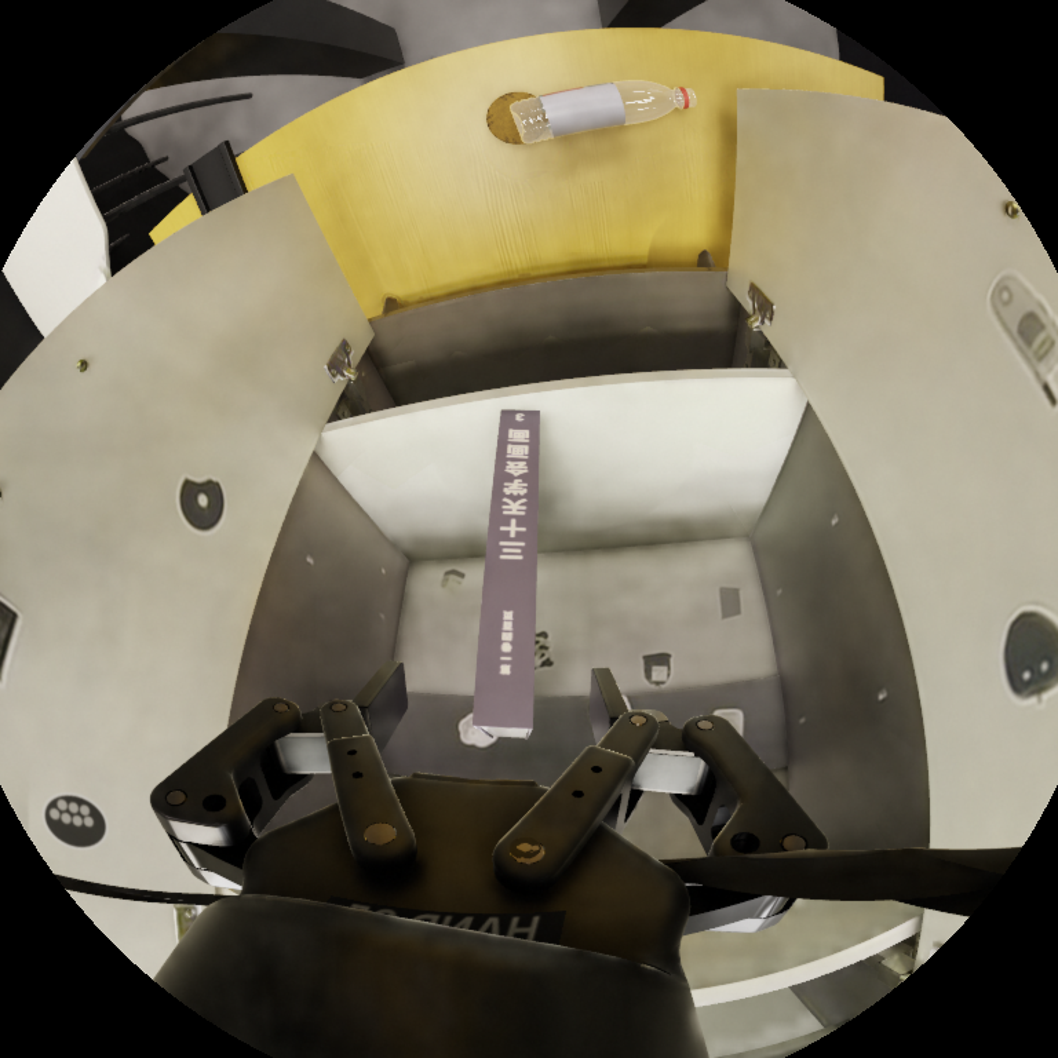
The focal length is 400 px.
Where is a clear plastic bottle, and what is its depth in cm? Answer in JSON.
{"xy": [580, 101], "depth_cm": 26.4}
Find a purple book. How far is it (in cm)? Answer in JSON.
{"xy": [498, 690], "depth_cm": 22.5}
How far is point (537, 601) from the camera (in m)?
0.537
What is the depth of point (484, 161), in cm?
37.4
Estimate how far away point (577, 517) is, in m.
0.495
